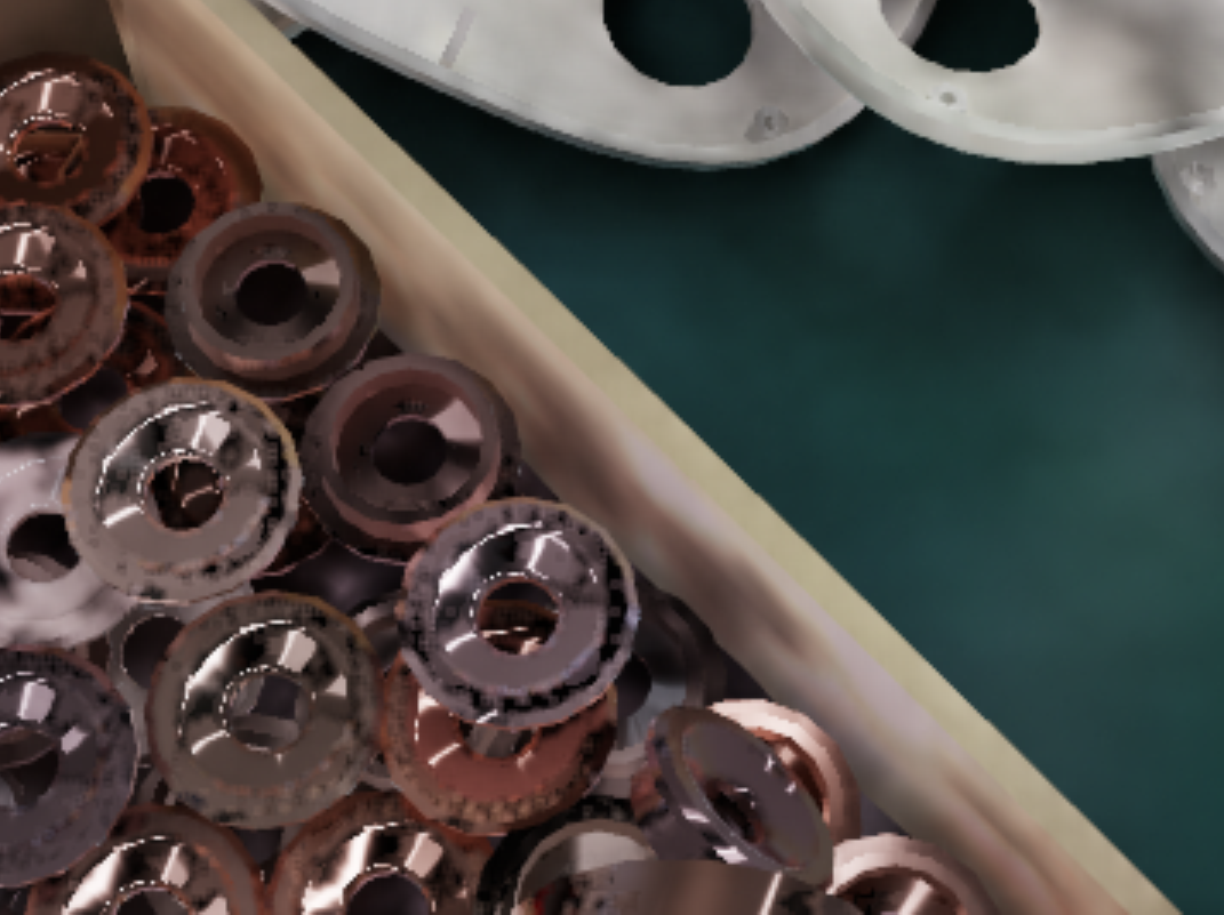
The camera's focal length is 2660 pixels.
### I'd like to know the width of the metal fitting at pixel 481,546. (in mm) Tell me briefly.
It's about 21 millimetres across.

